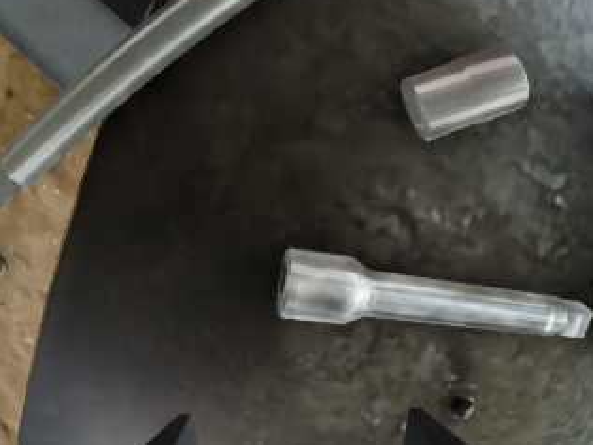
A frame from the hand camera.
What's the camera's distance to the silver socket at pixel x=473, y=76? Use a full sentence.
The silver socket at pixel x=473, y=76 appears at a camera distance of 15.6 cm.
please estimate depth for the silver extension bar at pixel x=350, y=295
Use a full sentence.
The camera depth at the silver extension bar at pixel x=350, y=295 is 17.1 cm.
Looking at this photo, what's the depth of point x=442, y=70? Tell me briefly.
Looking through the camera, point x=442, y=70 is about 16.0 cm away.
Determine whether point x=106, y=0 or point x=420, y=302 is closer to the camera. Use a full sentence.
Between point x=106, y=0 and point x=420, y=302, the one that comes first in depth is point x=420, y=302.
How far from the camera would you say point x=510, y=312 is? Tell me briefly.
Point x=510, y=312 lies at roughly 18.4 cm from the camera.
Say the depth of point x=427, y=112. Use a full sentence.
The estimated depth of point x=427, y=112 from the camera is 15.7 cm.
Can you tell how far point x=518, y=296 is from the camera? Tell me briefly.
The photo places point x=518, y=296 at a depth of 18.8 cm.
Give an estimate of the distance between the silver extension bar at pixel x=350, y=295 and the silver socket at pixel x=473, y=76. Use a full sentence.
The silver extension bar at pixel x=350, y=295 and the silver socket at pixel x=473, y=76 sit about 8.2 cm from each other.
